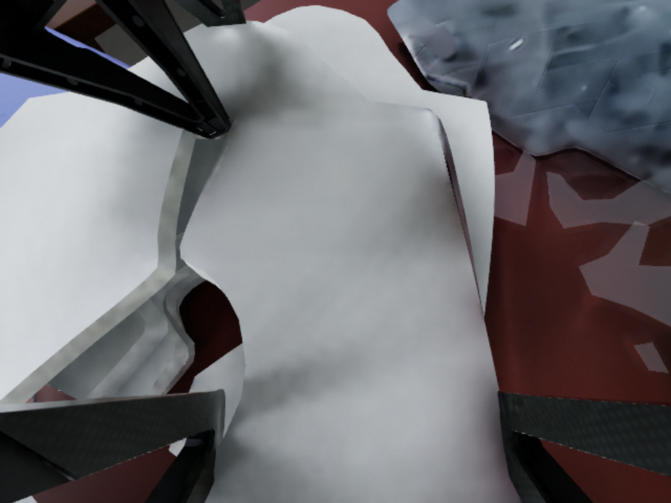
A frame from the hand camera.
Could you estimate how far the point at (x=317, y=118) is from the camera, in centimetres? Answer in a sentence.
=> The point at (x=317, y=118) has a depth from the camera of 11.9 centimetres.
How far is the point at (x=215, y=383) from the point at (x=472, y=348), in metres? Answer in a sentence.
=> The direct distance between the point at (x=215, y=383) and the point at (x=472, y=348) works out to 0.091 metres.
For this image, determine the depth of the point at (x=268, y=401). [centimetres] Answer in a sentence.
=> The z-distance from the camera to the point at (x=268, y=401) is 7.5 centimetres.
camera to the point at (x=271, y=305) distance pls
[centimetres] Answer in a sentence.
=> The depth of the point at (x=271, y=305) is 8.6 centimetres.
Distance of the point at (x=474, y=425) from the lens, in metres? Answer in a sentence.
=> Seen from the camera, the point at (x=474, y=425) lies at a depth of 0.073 metres.
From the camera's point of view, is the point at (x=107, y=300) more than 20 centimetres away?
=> no
